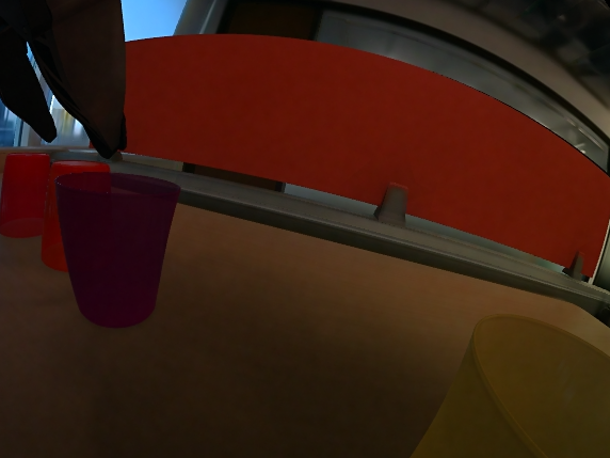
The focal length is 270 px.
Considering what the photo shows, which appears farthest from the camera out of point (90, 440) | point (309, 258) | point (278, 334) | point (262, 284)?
point (309, 258)

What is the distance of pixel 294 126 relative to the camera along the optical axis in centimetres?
49.7

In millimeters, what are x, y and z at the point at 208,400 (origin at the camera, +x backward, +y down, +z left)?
(-101, 80, 44)

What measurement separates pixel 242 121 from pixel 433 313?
1.550 feet

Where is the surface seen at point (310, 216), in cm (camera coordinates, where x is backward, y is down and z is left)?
(-49.1, -2.3, -1.1)

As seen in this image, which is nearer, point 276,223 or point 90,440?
point 90,440

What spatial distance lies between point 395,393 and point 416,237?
39.8 cm

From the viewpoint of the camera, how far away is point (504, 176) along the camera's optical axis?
18.54 inches

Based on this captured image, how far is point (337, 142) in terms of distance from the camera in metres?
0.496

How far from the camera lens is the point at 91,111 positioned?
6.2 cm

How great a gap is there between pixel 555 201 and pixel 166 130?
94.2cm

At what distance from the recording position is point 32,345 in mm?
79

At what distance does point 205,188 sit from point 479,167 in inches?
22.30

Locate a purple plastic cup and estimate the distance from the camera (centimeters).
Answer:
(113, 212), 10.0 centimeters

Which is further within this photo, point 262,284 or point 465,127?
point 465,127

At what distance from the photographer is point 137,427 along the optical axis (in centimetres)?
7.2

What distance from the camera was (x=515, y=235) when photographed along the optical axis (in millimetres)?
493

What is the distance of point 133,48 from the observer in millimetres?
479
